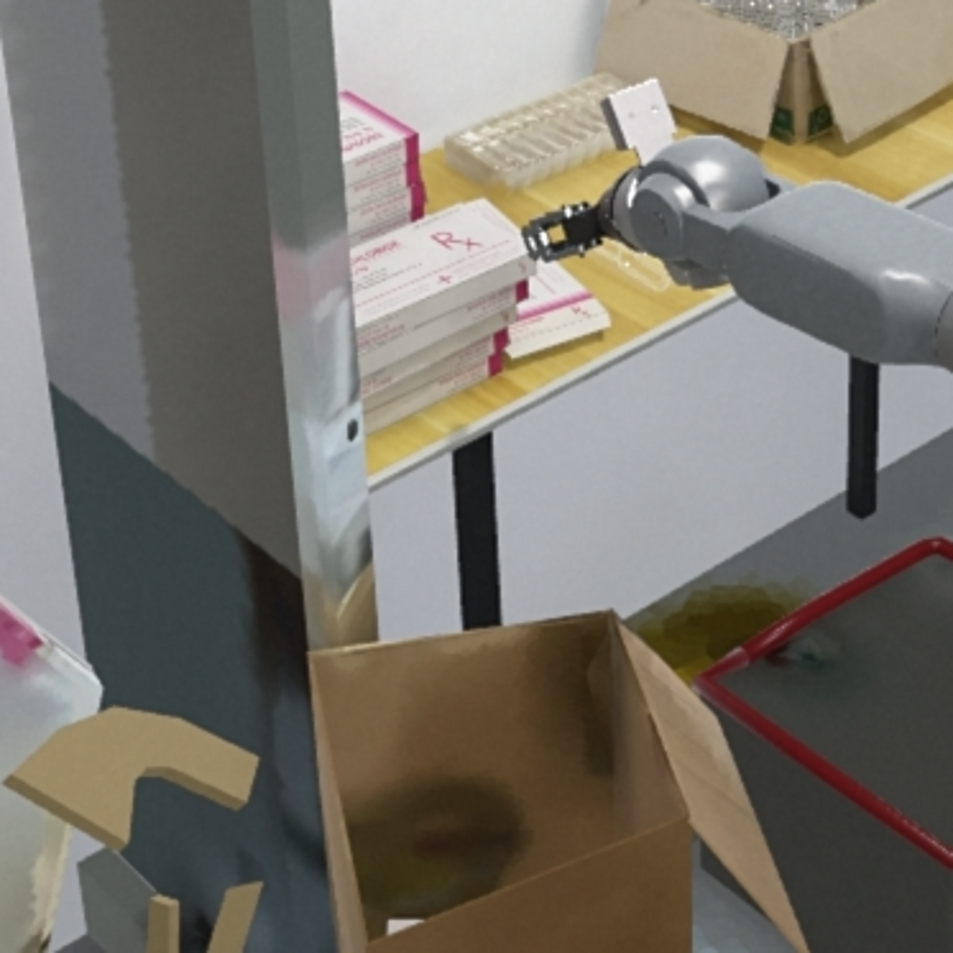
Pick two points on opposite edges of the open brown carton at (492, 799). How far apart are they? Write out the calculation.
Actual size ~ 32.0 cm
Opposite edges: (322, 815), (740, 777)
Size in the image = sqrt((740 - 322)**2 + (815 - 777)**2) = 420 px
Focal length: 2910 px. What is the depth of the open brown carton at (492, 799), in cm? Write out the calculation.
Distance from the camera = focal length * actual size / size in the image = 2910 * 32.0 / 420 = 221.7 cm
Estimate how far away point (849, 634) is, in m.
2.972
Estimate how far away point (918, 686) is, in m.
2.896
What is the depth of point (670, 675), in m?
2.292
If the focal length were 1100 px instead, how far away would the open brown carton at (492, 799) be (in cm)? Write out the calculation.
Distance from the camera = focal length * actual size / size in the image = 1100 * 32.0 / 420 = 83.8 cm
